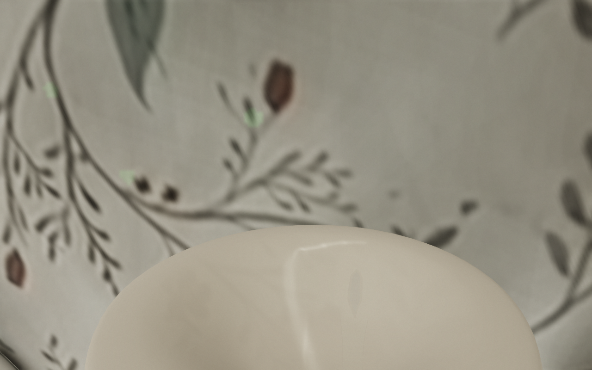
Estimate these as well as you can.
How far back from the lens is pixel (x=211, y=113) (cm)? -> 9.7 cm.
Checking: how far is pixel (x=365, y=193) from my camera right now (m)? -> It's roughly 0.092 m from the lens.
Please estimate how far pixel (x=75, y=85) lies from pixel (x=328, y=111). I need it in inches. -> 2.1 in or so.
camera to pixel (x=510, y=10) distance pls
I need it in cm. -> 7.6 cm or so.
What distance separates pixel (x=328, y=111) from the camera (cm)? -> I'd estimate 9.0 cm.
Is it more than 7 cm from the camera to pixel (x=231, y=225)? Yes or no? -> yes
